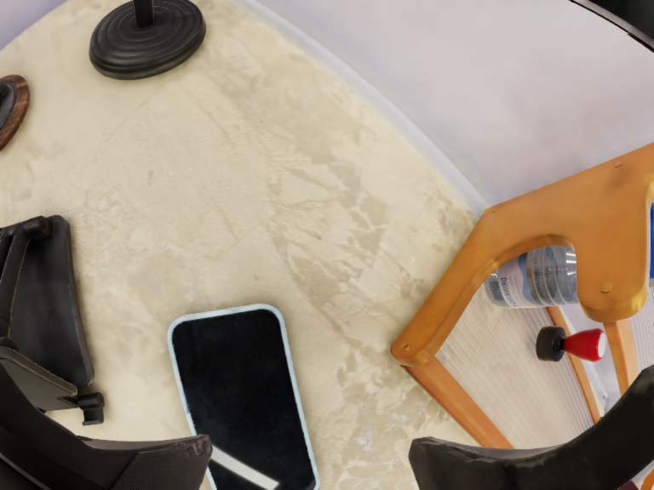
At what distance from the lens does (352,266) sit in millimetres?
225

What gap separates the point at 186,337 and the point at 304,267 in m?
0.093

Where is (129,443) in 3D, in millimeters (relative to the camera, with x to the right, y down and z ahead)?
(-62, 62, 65)

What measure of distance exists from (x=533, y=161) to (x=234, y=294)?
0.288 metres

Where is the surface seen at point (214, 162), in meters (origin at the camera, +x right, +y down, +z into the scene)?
(-0.082, -0.060, 0.203)

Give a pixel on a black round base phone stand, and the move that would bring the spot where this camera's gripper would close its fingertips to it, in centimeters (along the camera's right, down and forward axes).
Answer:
[150, 51], offset (-13.8, -24.0, 6.7)

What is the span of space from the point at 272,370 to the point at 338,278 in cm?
8.2

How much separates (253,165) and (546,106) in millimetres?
247

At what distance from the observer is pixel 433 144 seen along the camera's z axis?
0.992ft

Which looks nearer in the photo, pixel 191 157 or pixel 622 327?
pixel 622 327

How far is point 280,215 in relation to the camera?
0.699ft

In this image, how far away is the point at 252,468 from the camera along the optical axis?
6.23 inches

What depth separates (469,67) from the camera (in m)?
0.208

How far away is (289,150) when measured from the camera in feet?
0.740

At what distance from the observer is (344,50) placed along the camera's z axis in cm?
27.0

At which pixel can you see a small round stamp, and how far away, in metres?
(587, 343), 0.203 metres

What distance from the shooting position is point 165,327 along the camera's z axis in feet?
0.560

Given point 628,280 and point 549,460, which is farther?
point 628,280

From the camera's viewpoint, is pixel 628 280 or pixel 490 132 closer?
pixel 628 280
